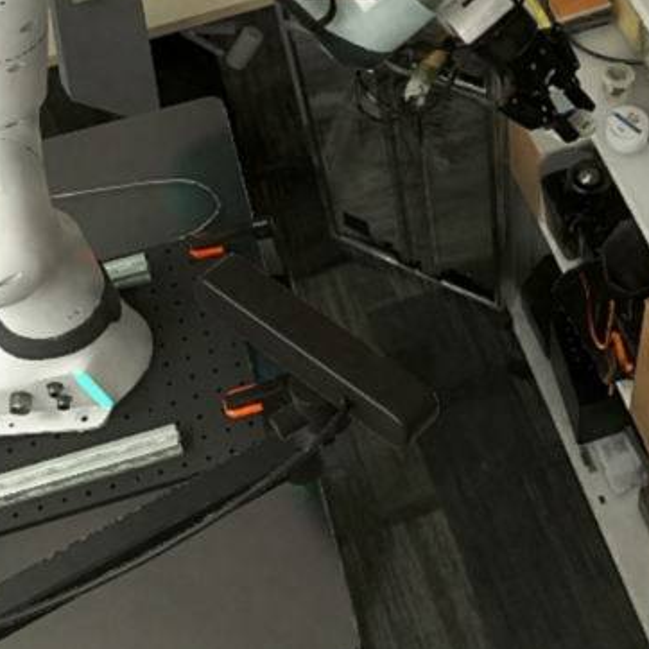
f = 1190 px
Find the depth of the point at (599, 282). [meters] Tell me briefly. Maybe 1.76 m.
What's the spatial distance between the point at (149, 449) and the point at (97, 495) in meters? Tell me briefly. That's roughly 0.07 m.
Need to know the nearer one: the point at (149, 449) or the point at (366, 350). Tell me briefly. The point at (366, 350).
